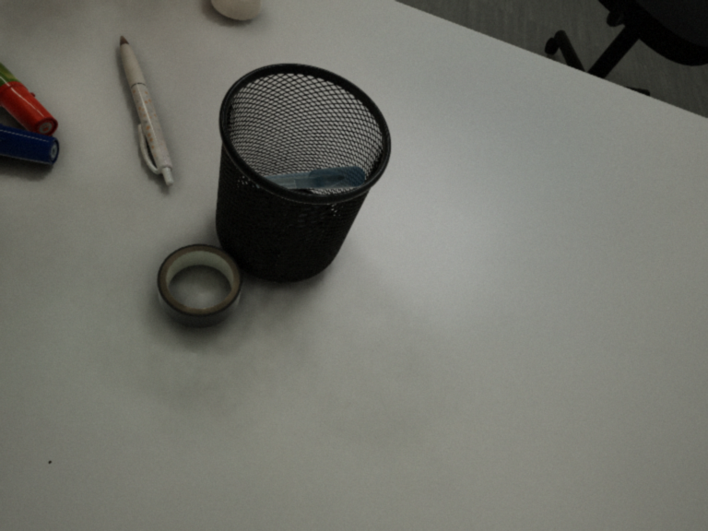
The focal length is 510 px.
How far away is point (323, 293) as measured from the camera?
33.6 centimetres

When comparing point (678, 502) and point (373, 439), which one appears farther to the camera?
point (678, 502)

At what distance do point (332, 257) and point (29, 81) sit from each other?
24.3 cm

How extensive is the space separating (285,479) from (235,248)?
0.13 m

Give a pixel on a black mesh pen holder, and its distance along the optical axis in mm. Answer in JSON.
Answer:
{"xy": [300, 249], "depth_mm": 289}

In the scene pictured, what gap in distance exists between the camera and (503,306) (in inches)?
14.61

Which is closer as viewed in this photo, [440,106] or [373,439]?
[373,439]

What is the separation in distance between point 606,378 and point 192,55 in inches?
15.60

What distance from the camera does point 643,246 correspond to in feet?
1.45

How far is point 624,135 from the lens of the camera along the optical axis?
51.4 centimetres

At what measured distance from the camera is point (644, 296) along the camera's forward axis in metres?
0.41

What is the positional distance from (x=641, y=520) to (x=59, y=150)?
43.9 cm

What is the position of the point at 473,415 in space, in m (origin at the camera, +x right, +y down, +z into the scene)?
(0.075, 0.095, 0.324)

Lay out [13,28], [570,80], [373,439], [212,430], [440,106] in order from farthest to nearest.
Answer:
[570,80]
[440,106]
[13,28]
[373,439]
[212,430]

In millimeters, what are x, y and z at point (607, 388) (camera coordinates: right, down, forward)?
(179, 87, 362)

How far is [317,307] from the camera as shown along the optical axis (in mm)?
330

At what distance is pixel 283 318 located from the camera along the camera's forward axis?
1.050 ft

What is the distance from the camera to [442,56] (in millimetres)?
494
